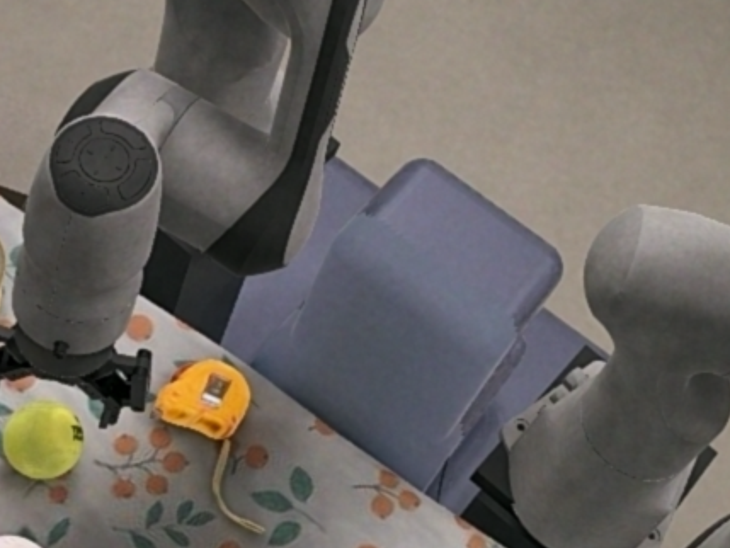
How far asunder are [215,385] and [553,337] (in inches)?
30.69

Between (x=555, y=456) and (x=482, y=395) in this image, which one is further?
(x=482, y=395)

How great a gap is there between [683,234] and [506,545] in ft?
1.430

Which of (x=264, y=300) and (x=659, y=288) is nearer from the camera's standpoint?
(x=659, y=288)

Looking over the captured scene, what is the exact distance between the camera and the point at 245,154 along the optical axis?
1.034 m

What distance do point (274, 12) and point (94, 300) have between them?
0.302 m

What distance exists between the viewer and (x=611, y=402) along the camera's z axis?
1232 mm

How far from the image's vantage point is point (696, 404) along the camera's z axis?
1.203 m

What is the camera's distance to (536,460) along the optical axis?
1.357m

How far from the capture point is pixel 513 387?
1.951m

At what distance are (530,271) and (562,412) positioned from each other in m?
0.236

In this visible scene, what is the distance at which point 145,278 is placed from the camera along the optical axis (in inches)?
60.54

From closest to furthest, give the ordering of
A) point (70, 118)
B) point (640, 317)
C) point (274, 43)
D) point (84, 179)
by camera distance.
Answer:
point (84, 179) < point (70, 118) < point (640, 317) < point (274, 43)

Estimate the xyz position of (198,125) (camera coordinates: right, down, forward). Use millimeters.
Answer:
(-115, -103, 1038)

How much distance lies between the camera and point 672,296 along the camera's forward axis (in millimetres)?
1091

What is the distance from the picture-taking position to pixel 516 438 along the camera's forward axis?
4.644ft

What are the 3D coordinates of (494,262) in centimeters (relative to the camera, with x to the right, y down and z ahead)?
(13.3, -1.1, 153.0)
